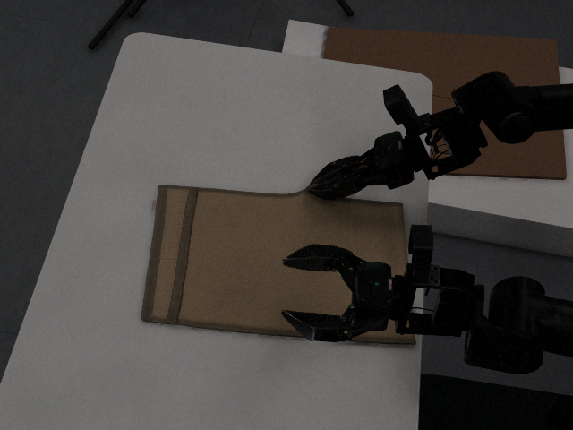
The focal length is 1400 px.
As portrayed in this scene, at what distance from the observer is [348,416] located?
6.614ft

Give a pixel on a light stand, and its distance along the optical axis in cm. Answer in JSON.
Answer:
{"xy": [109, 26], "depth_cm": 410.1}

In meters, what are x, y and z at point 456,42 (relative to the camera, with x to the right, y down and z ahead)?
(0.491, -0.498, 4.059)

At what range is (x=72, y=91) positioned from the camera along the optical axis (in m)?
3.880

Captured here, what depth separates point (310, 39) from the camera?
13.172ft

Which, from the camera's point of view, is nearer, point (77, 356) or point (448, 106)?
point (77, 356)

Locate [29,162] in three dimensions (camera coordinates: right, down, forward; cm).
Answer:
(-66.3, -13.5, 363.0)

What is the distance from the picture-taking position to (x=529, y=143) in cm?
371.8

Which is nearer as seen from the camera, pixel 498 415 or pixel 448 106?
pixel 498 415

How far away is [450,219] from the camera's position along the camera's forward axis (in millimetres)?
3532

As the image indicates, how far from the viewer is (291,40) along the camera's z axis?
4.002 meters

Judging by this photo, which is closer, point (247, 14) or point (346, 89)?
point (346, 89)

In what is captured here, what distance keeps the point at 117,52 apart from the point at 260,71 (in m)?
1.468

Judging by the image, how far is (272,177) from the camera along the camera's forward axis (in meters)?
2.415

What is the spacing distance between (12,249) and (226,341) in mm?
1397

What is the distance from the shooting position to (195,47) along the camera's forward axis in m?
2.694

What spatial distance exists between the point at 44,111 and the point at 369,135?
1504 mm

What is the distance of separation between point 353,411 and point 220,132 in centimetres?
67.6
